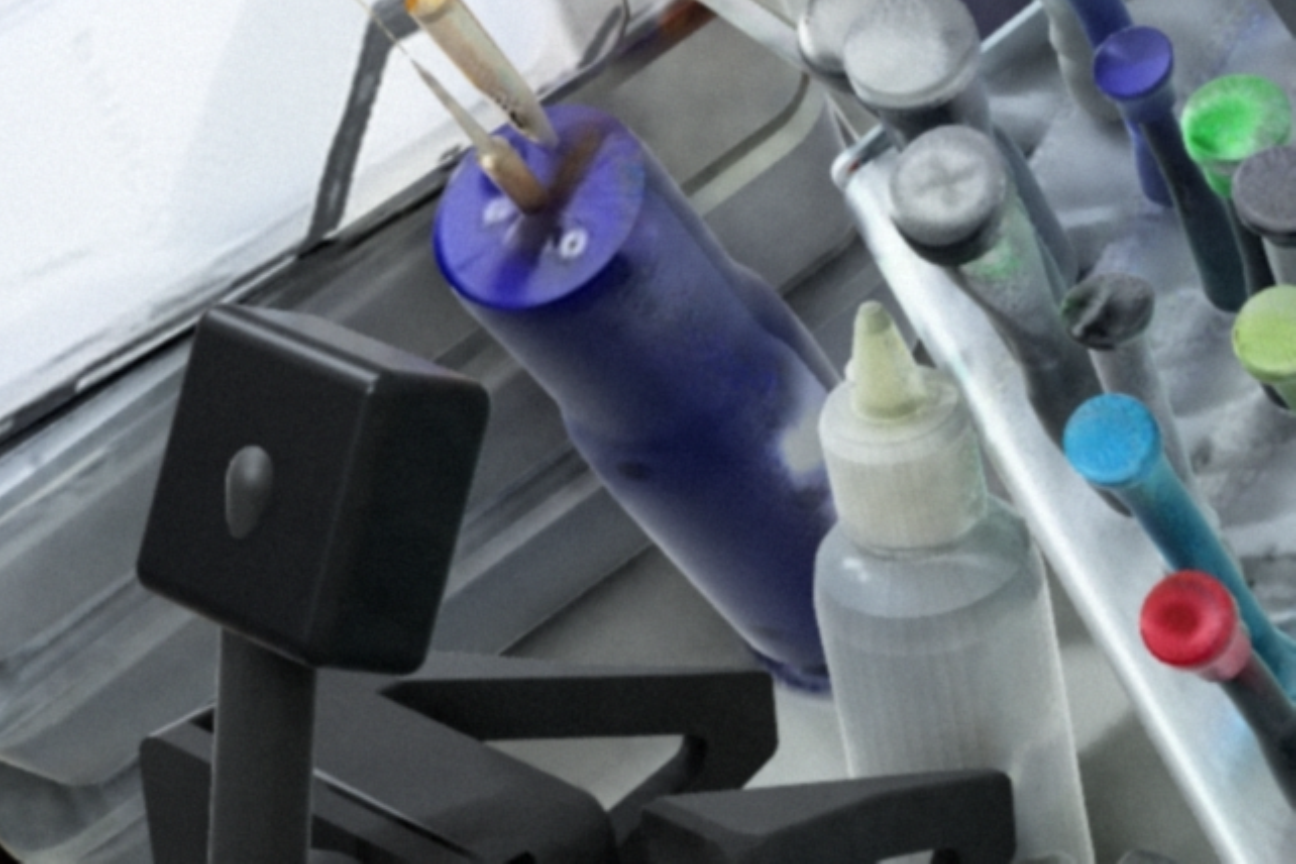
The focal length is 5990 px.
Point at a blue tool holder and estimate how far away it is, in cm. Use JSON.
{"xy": [546, 269], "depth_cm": 89.2}
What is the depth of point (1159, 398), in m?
0.813
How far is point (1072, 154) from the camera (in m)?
0.901
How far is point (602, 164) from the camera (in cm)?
89.7
